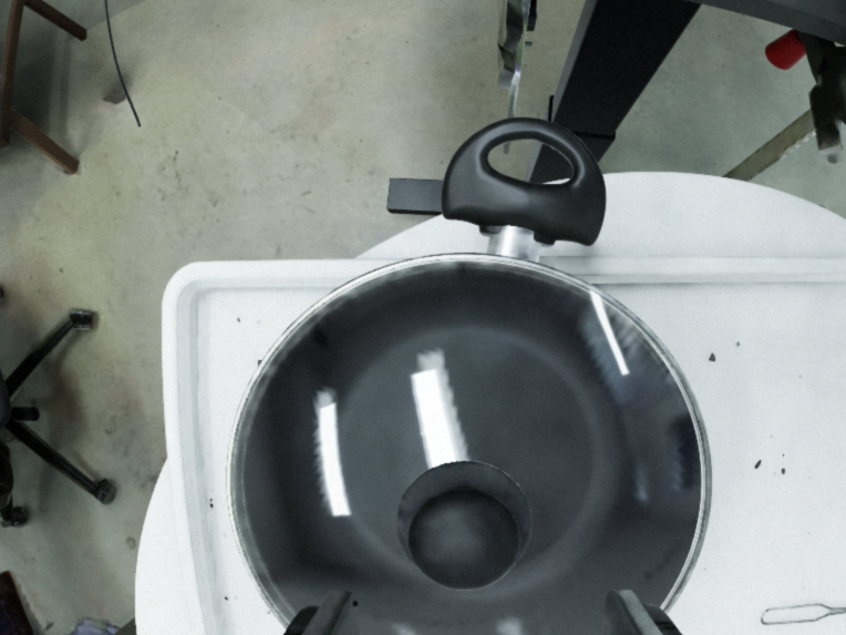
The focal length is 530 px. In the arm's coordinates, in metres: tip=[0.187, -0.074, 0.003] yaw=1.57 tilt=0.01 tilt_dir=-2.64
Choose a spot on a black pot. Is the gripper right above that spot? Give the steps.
Black pot: pixel (470, 198)
Where the gripper would land: (480, 541)
Gap right in the picture ≈ -0.005 m
Gap up in the picture ≈ 0.145 m
Picture right, in the arm's axes = (cos(yaw), sin(yaw)) = (cos(1.57), sin(1.57)) = (0.001, 1.000)
Picture up, in the arm's axes = (-sin(yaw), cos(yaw)) = (-1.000, 0.001)
Move = gap right × picture right + gap up × picture up = -0.005 × (0.001, 1.000) + 0.145 × (-1.000, 0.001) = (-0.145, -0.005) m
Target = tip + move = (0.187, -0.074) + (-0.145, -0.005) = (0.042, -0.079) m
Distance to move = √((-0.145)² + (-0.005)²) = 0.145 m
Lined up (within 0.02 m)? 0.145 ≥ 0.02, so no
